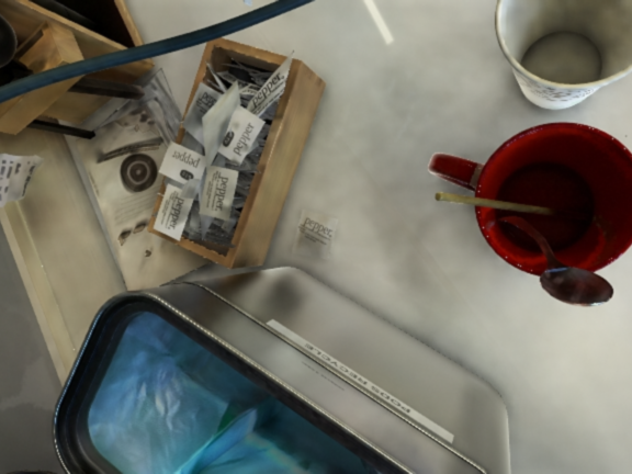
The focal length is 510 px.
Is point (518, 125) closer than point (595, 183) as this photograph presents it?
No

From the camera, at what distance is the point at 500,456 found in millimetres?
296

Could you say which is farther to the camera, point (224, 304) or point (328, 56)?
point (328, 56)

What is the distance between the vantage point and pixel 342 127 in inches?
17.91

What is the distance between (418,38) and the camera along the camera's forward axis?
433mm

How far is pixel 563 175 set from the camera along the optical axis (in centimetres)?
39.0

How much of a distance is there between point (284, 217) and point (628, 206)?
0.891 feet

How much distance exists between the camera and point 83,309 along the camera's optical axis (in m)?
0.468

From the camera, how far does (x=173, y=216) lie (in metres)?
0.421

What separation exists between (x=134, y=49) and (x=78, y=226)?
0.260m

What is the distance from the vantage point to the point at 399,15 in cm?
43.8

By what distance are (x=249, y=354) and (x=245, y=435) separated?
15.8 centimetres

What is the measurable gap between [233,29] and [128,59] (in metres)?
0.067

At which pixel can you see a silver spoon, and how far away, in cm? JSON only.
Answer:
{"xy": [589, 288], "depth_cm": 27.5}

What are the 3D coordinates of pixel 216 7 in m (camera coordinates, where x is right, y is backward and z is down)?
(-0.096, -0.496, -0.223)

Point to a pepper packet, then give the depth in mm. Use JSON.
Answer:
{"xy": [167, 218], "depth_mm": 423}

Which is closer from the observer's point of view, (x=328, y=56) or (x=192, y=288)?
(x=192, y=288)

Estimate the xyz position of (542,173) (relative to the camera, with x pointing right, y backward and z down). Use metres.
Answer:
(0.173, -0.395, -0.048)

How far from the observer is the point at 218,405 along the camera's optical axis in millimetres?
363
